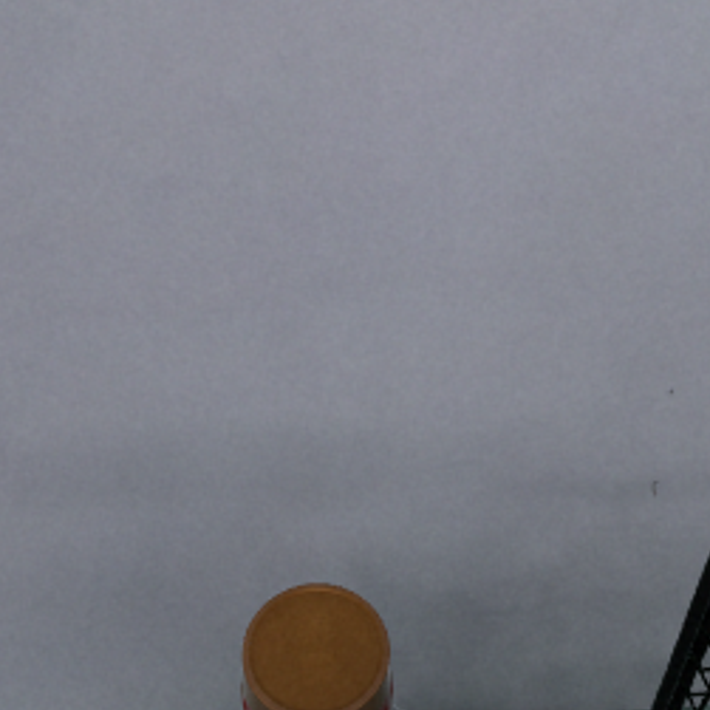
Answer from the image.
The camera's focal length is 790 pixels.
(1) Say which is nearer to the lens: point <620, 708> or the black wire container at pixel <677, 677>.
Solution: black wire container at pixel <677, 677>
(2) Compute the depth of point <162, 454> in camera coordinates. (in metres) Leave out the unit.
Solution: 0.291
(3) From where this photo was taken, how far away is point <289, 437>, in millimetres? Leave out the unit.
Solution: 291
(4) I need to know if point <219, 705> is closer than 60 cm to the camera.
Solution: Yes.
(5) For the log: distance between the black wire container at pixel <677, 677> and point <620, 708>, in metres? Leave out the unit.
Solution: 0.205
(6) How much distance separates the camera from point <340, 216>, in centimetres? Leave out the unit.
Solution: 23.6
